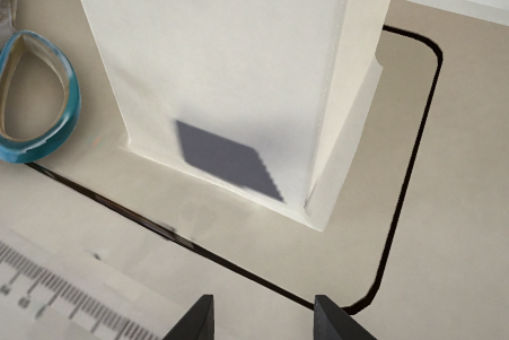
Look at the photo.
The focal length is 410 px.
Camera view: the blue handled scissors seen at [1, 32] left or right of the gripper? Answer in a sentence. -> Aligning the TCP with the blue handled scissors seen at [1, 32] requires a shift to the left.
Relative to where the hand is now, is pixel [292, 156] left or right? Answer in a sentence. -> Relative to the end effector, pixel [292, 156] falls on the right.
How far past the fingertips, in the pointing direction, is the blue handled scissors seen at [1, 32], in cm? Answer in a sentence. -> The remaining forward travel before the fingers are even with the blue handled scissors seen at [1, 32] is 15.5 cm.
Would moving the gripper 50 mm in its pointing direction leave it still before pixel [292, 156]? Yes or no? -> no
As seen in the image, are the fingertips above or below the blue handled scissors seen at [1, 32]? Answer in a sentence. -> The fingertips appear below the blue handled scissors seen at [1, 32] in the image.
